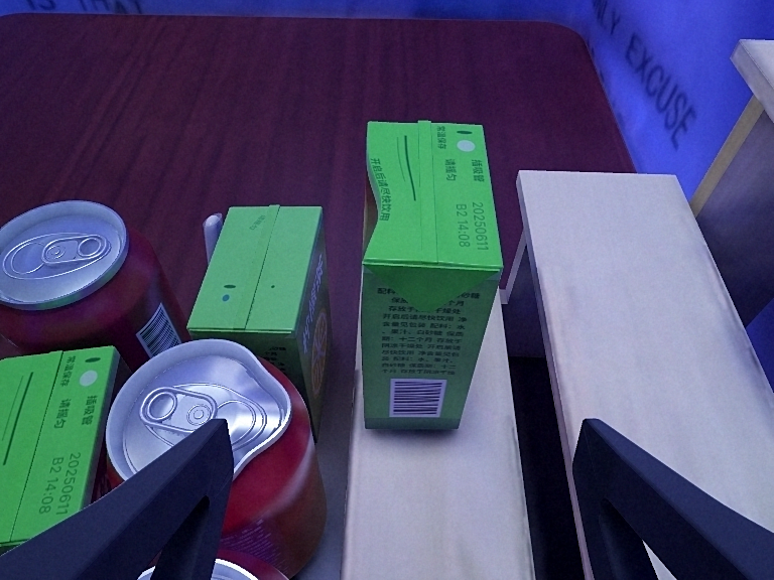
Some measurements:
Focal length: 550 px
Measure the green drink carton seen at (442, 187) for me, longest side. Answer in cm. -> Approximately 12 cm.
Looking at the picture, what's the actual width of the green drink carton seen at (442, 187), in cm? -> roughly 4 cm
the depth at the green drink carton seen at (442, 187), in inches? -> About 7 in from the camera.
